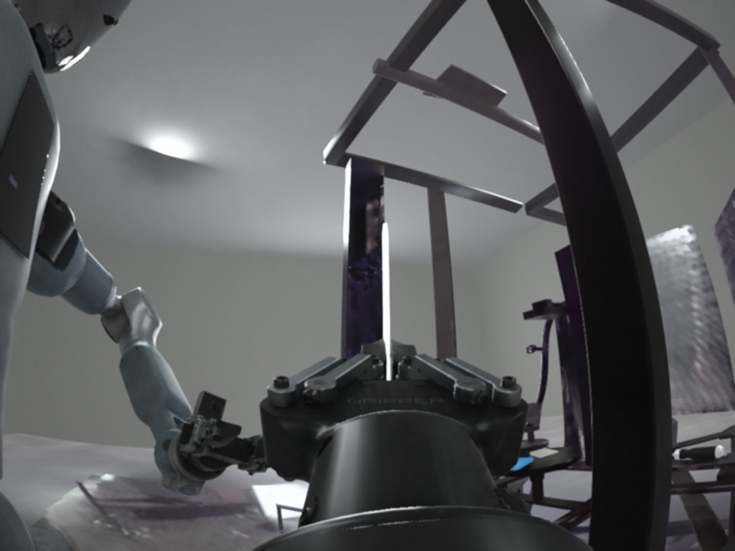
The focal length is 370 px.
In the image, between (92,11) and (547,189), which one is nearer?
(92,11)

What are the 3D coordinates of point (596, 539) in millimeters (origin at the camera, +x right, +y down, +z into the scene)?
(102, 117, 112)

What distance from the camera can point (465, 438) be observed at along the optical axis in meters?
0.09

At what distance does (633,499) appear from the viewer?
0.337 feet

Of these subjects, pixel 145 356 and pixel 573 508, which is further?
pixel 145 356

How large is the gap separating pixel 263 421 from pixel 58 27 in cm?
41.1

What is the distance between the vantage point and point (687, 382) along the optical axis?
1.052 feet

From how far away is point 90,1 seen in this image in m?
0.23

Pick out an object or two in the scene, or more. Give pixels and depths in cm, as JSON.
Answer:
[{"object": "black handled screwdriver", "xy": [703, 452], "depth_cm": 26.6}, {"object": "white table", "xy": [297, 503], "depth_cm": 166.6}, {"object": "round black disc", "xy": [540, 463], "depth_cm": 37.2}]

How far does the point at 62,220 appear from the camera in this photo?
359 millimetres

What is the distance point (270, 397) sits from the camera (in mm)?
114

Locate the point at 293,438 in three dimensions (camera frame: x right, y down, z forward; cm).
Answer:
(-2.2, 5.0, 10.3)

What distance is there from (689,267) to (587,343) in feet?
1.21

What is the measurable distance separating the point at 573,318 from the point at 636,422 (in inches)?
16.99

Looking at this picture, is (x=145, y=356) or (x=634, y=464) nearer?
(x=634, y=464)

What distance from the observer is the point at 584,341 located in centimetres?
46.9

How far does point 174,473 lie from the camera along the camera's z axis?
41.5 centimetres

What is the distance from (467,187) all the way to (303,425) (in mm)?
562
